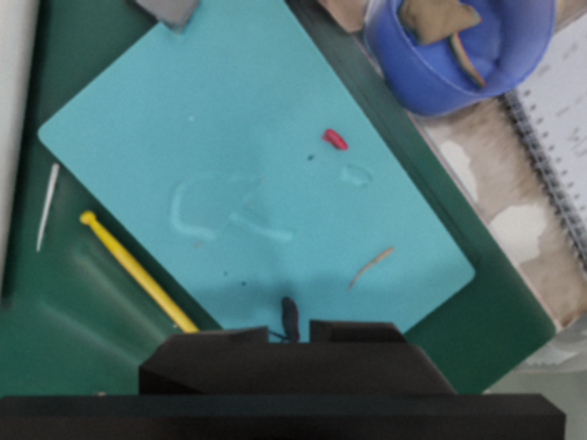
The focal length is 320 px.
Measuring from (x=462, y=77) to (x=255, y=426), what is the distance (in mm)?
192

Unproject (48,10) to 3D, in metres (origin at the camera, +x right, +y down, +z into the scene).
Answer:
(-0.117, -0.101, 0.154)

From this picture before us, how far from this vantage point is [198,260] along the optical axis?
0.169 meters

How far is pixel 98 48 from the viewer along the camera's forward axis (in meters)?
0.158

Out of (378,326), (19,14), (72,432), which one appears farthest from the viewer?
(19,14)

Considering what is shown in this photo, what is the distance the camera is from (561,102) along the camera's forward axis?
17.3cm

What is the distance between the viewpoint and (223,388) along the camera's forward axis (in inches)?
2.75

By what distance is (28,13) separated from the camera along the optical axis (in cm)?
14.0

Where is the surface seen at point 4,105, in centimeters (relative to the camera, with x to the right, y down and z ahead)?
(-12.7, -5.1, 14.2)

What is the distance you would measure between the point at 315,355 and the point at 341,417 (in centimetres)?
2.3

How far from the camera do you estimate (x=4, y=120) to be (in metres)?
0.143

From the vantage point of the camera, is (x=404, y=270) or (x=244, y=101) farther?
(x=404, y=270)

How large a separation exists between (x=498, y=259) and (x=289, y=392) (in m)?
0.179

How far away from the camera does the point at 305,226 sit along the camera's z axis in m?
0.170

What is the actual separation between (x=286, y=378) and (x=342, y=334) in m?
0.020

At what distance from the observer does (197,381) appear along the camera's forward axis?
0.234ft

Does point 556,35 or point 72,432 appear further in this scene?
point 556,35
